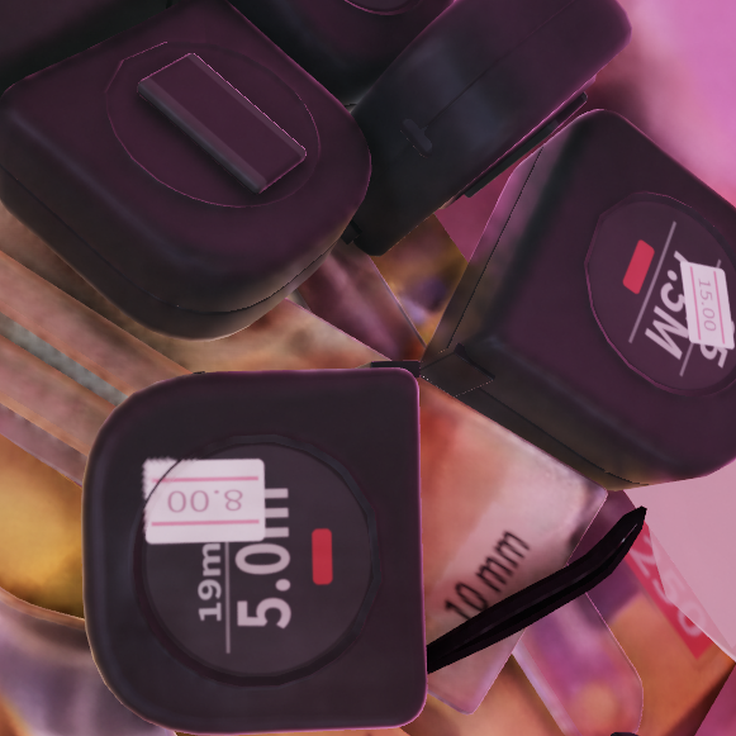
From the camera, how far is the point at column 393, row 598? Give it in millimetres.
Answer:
roughly 151 mm
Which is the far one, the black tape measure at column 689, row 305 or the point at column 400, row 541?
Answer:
the black tape measure at column 689, row 305
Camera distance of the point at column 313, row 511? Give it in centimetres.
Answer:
roughly 14.8 cm
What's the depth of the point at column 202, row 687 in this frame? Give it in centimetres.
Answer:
roughly 14.1 cm
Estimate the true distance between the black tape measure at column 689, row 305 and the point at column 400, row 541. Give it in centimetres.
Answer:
roughly 10.8 cm
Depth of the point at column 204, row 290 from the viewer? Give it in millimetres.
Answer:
roughly 157 mm
